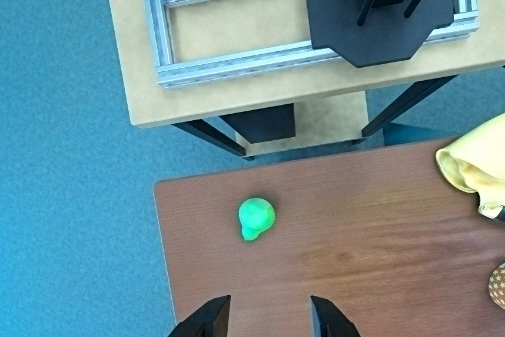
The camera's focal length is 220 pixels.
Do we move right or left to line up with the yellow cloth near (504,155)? right
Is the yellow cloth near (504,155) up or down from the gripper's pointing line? up
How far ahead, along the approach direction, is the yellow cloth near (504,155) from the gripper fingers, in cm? 8.7cm
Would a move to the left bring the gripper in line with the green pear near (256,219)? yes
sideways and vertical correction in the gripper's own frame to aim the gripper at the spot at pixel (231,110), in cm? left by 6.3cm, up by 19.4cm
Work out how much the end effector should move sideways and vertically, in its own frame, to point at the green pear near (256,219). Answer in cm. left by 2.1cm, up by 5.1cm
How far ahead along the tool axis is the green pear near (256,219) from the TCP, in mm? 92mm
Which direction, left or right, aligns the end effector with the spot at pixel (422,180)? right
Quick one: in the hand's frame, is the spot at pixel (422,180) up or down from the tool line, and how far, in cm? up by 9.4cm
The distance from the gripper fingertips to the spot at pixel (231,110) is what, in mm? 258mm
